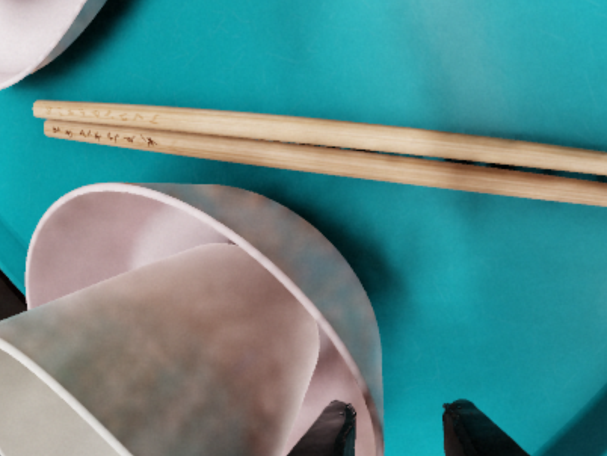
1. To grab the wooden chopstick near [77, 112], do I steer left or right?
Left
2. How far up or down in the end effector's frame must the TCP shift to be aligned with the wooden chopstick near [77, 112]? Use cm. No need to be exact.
Up by 6 centimeters
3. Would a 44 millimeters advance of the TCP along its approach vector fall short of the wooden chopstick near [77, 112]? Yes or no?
Yes
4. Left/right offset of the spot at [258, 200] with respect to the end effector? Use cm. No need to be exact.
Left by 4 centimeters
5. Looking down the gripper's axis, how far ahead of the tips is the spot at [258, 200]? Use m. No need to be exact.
0.04 meters
